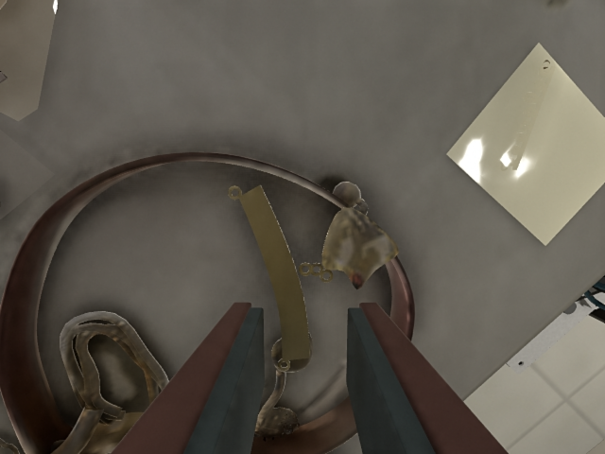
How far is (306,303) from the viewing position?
0.096 meters

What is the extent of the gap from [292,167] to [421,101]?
4.3cm

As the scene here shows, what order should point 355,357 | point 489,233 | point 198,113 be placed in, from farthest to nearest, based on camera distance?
point 489,233, point 198,113, point 355,357

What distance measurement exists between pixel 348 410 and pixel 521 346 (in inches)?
2.91

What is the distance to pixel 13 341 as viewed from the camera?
7.7cm

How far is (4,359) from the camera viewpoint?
0.075 metres

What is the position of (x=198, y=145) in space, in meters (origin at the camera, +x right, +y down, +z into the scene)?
(-0.029, -0.023, 0.079)

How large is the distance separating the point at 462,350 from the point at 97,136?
14.2 centimetres

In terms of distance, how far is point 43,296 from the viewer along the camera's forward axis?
85 mm

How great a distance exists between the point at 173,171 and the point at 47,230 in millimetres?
33

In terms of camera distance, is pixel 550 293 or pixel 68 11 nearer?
pixel 68 11

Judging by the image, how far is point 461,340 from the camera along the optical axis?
108mm

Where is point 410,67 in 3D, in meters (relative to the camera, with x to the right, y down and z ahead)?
(0.031, -0.046, 0.081)

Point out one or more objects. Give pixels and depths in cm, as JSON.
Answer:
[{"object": "reddish-brown choker", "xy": [30, 398], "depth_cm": 8.4}, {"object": "gold bar pendant", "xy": [263, 222], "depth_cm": 6.3}, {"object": "pale yellow rectangle", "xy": [527, 131], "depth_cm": 8.7}]

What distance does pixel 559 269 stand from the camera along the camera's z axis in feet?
0.344

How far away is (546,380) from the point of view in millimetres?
1167

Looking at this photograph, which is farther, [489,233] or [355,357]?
[489,233]

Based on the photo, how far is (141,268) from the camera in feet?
0.283
